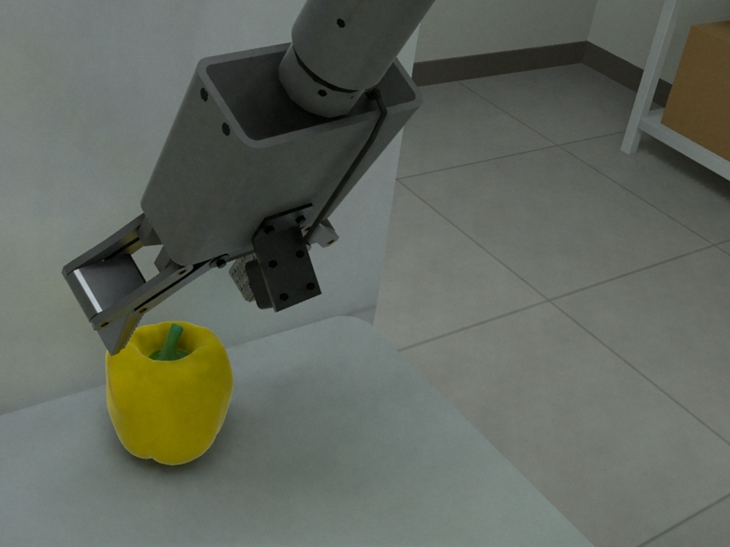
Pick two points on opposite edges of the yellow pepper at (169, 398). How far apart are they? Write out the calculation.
Physical span ≈ 8.6 cm
Edges: (168, 321), (171, 465)
Apparent span = √((171 - 168)² + (465 - 321)²) = 144 px
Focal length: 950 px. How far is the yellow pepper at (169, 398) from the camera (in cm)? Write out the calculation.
Distance from the camera = focal length × physical span / apparent span = 950 × 8.6 / 144 = 56.7 cm
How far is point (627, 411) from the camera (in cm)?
185.5
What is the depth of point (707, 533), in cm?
161.4
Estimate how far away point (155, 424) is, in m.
0.543
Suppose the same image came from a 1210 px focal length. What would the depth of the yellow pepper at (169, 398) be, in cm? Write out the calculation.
Distance from the camera = focal length × physical span / apparent span = 1210 × 8.6 / 144 = 72.3 cm
